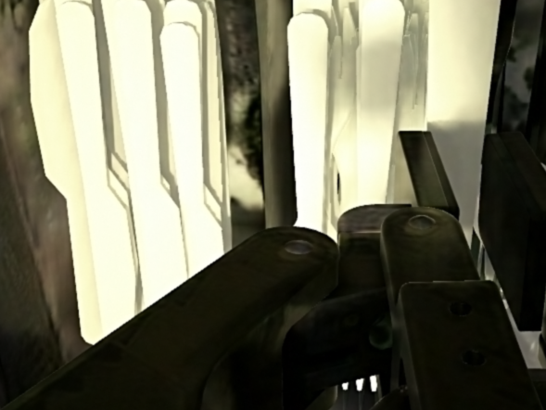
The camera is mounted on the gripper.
whats closer to the camera the disposable utensil at (184,99) or point (488,160)
Format: JSON
=> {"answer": "point (488,160)"}
As seen in the photo, which lies farther from the camera: point (311,179) or point (62,293)? Format: JSON
=> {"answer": "point (62,293)"}
What's the camera depth reading for point (422,197), in centimetres? Format: JSON
=> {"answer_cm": 13.5}
In terms of distance to the camera, which is greater: point (159,59) or point (390,275)? Format: JSON
=> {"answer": "point (159,59)"}
Estimate the camera's range to point (296,213). Answer in centimetres. Format: JSON
=> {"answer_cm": 35.8}
